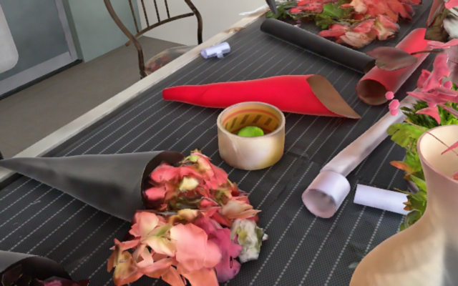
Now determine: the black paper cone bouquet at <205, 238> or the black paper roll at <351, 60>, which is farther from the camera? black paper roll
